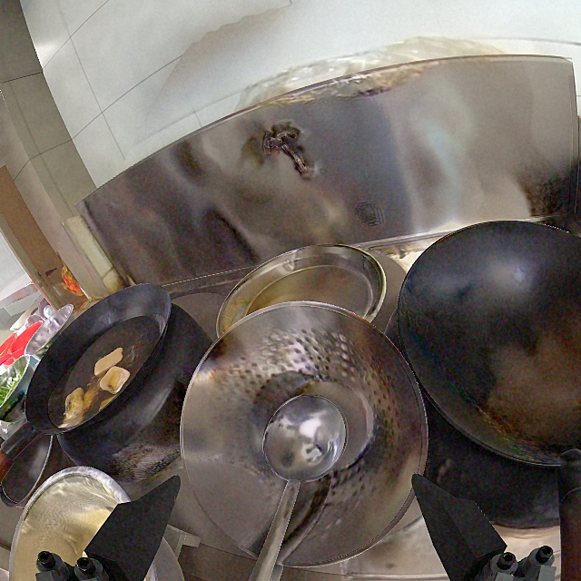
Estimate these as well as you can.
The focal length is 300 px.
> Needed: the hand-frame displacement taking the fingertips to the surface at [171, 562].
0.127 m to the left / 0.203 m down / 0.070 m forward
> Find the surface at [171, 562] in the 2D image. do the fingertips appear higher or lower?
higher
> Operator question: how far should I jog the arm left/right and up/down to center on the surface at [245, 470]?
0.062 m to the left / 0.166 m down
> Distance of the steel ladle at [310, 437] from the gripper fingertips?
0.278 m
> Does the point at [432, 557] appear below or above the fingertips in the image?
below
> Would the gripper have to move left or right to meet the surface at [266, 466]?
left
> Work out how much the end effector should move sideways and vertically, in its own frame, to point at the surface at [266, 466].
0.035 m to the left / 0.164 m down
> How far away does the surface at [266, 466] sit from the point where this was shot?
0.355 m
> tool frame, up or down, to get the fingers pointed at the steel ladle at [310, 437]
down
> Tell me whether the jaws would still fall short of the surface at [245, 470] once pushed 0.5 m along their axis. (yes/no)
no
